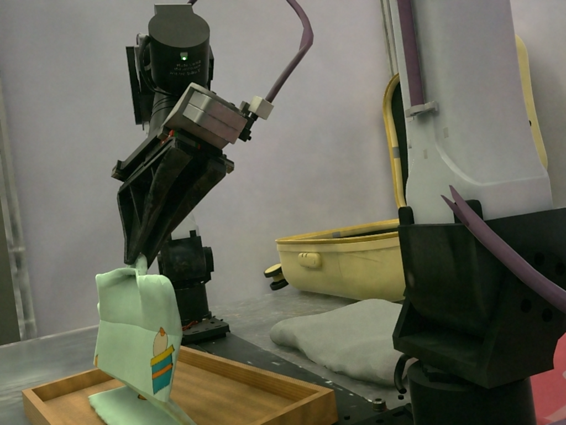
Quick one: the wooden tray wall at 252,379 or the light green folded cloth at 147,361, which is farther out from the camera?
wooden tray wall
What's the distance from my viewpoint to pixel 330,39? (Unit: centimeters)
135.3
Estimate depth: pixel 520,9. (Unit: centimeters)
107.0
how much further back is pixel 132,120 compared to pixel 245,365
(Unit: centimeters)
61.6
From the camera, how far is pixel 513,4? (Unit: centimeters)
108.4
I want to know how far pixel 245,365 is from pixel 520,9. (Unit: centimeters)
101.1
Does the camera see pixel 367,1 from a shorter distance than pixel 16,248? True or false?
False
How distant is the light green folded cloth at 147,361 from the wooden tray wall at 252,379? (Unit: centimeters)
12.5
